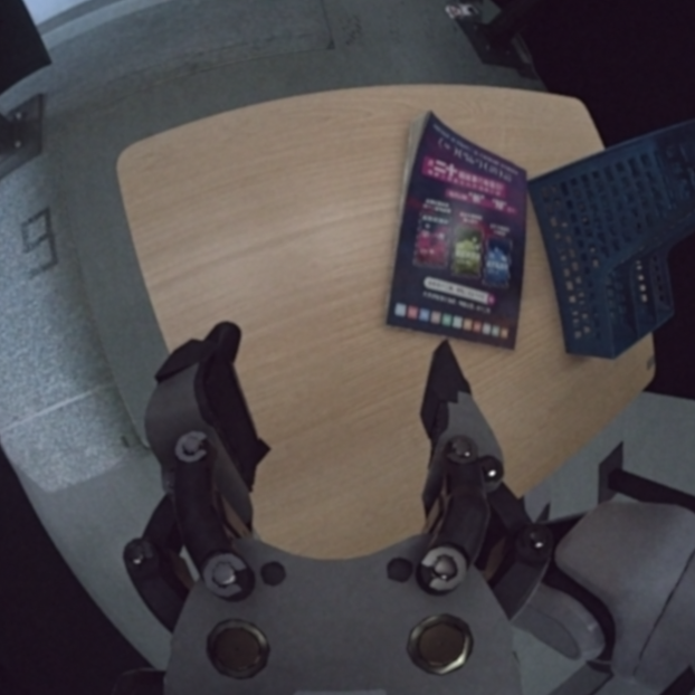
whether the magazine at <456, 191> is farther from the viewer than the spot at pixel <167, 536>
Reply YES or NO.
YES
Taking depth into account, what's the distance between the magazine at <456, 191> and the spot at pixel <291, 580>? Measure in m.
0.419 meters
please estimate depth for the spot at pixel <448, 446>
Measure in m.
0.084 meters
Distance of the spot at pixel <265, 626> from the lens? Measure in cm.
5.1 centimeters
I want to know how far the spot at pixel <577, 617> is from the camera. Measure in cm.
27.3 centimeters
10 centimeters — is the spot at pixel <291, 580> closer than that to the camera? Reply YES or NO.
YES
